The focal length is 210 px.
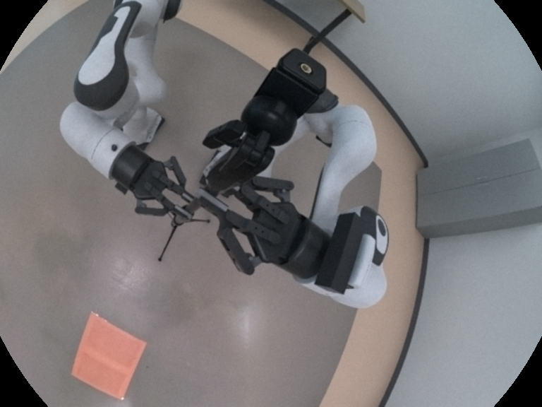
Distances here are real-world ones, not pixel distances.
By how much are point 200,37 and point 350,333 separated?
8.408ft

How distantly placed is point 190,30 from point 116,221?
1396mm

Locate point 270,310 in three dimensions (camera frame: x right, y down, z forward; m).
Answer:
(-0.002, 0.609, 1.077)

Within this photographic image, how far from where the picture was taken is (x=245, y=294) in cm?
102.4

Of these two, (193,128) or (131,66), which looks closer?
(131,66)

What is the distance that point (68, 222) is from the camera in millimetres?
626

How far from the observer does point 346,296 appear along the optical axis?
0.28 metres

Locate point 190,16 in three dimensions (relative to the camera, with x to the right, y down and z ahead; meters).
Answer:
(-0.644, -1.487, 1.089)

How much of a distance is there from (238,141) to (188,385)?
1259 mm

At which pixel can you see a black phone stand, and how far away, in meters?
[242, 160], 0.127 meters

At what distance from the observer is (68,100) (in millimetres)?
639

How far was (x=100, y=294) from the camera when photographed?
65.4cm

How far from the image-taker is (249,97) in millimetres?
1239

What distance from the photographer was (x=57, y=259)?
0.56 m

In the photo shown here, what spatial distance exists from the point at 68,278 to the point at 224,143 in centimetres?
107.3

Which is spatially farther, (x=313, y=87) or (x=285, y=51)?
(x=285, y=51)

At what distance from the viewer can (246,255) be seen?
0.22 meters

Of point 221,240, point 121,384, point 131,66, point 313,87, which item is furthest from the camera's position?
point 121,384
